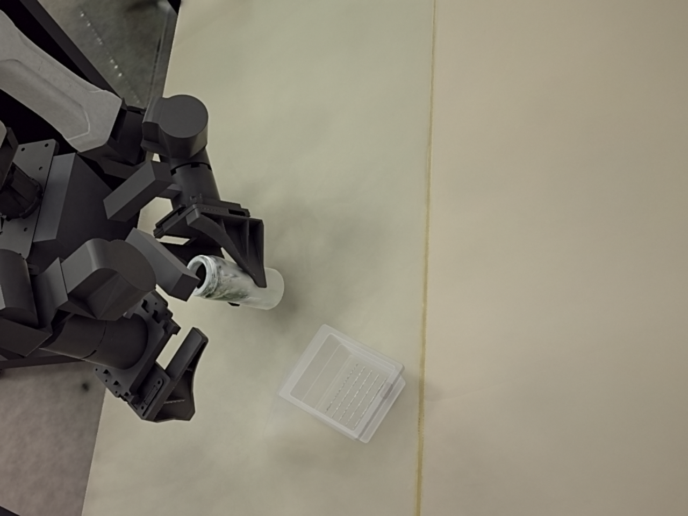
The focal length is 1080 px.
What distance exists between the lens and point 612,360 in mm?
1129

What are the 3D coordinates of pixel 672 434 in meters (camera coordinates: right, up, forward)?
(0.327, -0.175, 1.071)

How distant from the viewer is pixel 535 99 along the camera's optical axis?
132.9cm

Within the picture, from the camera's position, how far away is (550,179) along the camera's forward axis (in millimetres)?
1265

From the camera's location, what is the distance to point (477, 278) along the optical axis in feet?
4.049

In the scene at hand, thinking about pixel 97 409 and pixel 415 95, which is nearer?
pixel 415 95

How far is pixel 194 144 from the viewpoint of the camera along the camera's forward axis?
1212 millimetres

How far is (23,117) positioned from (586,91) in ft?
3.504

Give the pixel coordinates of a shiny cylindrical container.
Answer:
(213, 285)

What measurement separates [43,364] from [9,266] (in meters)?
1.475

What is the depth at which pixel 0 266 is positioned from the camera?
0.924 m

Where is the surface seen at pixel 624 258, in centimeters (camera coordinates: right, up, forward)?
(30.8, -0.1, 118.2)

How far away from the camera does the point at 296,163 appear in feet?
4.639

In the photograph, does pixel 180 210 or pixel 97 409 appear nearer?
pixel 180 210

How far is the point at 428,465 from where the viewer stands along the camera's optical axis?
1.145 m

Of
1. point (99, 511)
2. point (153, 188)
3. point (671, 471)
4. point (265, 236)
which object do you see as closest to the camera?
point (671, 471)

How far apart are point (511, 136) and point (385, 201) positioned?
0.173 metres

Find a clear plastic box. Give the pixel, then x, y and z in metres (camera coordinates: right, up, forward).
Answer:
(360,404), at (0.018, -0.164, 1.206)

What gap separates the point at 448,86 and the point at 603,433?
0.512 m
